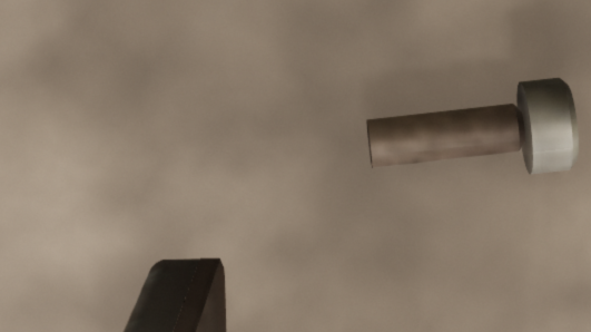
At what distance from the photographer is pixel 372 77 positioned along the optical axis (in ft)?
0.691

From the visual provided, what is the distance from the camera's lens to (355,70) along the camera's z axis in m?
0.210

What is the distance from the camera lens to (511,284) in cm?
21.6

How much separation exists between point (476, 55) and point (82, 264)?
58 millimetres

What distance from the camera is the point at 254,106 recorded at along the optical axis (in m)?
0.211

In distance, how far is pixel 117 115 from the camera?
0.211 metres

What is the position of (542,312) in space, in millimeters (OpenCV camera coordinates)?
(33, 20, 217)

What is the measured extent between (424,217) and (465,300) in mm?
13

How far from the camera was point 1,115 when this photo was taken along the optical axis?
0.210 metres

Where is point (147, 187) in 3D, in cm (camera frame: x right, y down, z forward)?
(-1.9, 0.3, 21.2)

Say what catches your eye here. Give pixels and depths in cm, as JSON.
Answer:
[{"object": "bolt", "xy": [530, 128], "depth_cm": 20.0}]

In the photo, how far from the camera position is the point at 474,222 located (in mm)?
215

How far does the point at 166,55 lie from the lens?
20.9 cm
